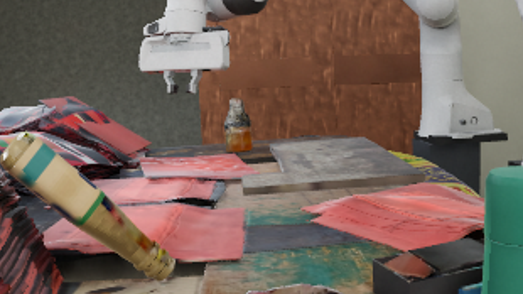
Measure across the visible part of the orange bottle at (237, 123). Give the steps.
Physical size ~ 11.6 cm
Edge pixels: (236, 101), (239, 151)
Size in pixels = sqrt((239 - 236)**2 + (151 - 101)**2) = 50 px
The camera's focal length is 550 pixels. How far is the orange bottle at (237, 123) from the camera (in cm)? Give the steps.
Depth = focal length * physical size / size in pixels = 550 * 11.6 / 50 = 127.6 cm
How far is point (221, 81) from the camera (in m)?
2.364
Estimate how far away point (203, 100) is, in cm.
239.2
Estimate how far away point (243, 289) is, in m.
0.468
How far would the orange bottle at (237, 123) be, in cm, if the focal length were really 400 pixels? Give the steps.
Depth = focal length * physical size / size in pixels = 400 * 11.6 / 50 = 92.8 cm
